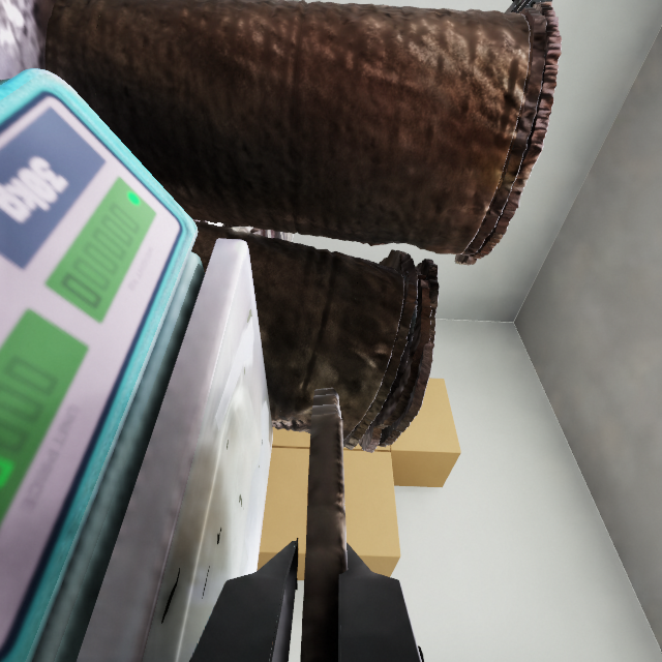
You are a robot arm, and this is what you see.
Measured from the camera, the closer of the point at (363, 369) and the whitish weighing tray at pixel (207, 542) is the whitish weighing tray at pixel (207, 542).
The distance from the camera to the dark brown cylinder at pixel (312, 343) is 34.2 cm.
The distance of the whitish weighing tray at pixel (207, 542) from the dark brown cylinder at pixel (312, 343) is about 19.0 cm.
